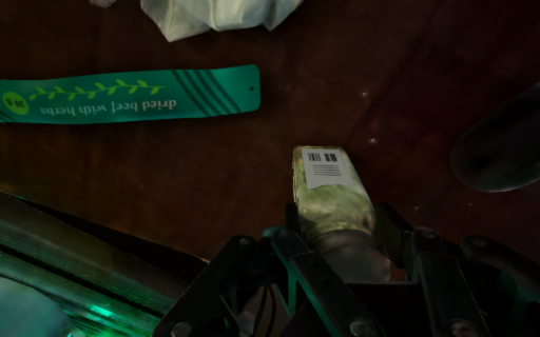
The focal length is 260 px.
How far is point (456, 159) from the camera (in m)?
0.203
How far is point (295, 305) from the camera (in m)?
0.097
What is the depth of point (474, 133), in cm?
19.5
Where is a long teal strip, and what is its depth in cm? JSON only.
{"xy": [99, 92], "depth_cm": 18.9}
